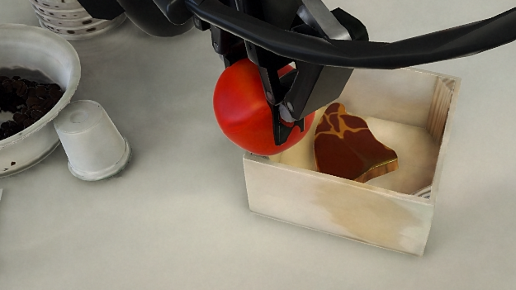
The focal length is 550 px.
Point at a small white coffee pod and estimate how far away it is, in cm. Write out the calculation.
Position in the image: (99, 135)
Edge pixels: (68, 157), (112, 123)
Size in the image = √((112 − 68)² + (157 − 123)²) = 56 px
Physical size ≈ 4.3 cm
Distance from the camera = focal length × physical size ÷ size in the image = 550 × 4.3 ÷ 56 = 42.2 cm
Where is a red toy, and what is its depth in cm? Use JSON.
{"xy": [243, 118], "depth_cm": 30.5}
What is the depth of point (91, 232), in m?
0.40
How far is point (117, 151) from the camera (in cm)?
43.2
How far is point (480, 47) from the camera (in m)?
0.11
